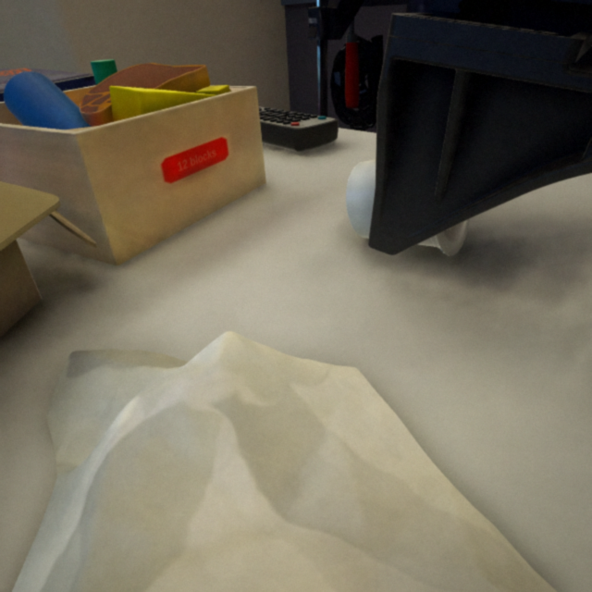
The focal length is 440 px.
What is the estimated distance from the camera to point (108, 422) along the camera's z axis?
0.393ft

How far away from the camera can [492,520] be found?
9.8 centimetres

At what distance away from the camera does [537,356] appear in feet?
0.47

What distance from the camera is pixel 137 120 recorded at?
20.1 centimetres

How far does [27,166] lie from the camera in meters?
0.20

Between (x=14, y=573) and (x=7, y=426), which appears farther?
(x=7, y=426)

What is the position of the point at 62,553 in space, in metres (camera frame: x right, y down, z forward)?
(-0.044, 0.048, 0.083)

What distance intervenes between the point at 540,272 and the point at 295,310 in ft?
0.34

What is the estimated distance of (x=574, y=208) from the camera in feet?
0.79

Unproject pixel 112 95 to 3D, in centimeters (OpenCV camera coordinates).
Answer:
(-9.3, -10.1, 22.4)

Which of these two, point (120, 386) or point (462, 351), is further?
point (462, 351)

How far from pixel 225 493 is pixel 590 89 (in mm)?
125

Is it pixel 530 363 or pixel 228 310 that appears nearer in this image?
pixel 530 363

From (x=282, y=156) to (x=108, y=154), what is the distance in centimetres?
19.0

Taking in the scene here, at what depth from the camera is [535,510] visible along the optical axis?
99 mm

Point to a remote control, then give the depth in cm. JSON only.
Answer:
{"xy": [285, 132], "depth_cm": 36.3}

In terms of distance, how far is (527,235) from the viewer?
0.22 metres

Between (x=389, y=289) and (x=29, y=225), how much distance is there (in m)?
0.13
